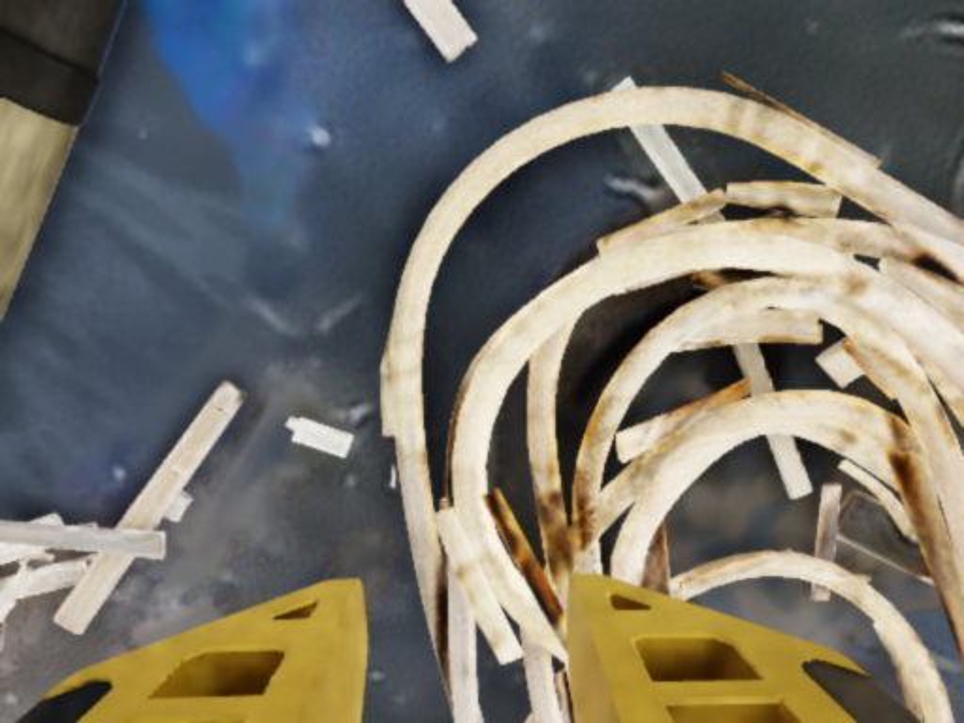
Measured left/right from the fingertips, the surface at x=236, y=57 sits six centimetres left.
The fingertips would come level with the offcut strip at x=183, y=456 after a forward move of ten centimetres.
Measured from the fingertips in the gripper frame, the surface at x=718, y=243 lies five centimetres right, four centimetres up and six centimetres forward.
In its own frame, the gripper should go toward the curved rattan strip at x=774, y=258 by seven centimetres right and four centimetres up.
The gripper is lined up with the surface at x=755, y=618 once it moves ten centimetres right and ten centimetres down.
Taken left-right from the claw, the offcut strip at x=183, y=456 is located nine centimetres left.
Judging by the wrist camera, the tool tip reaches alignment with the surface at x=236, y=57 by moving up.
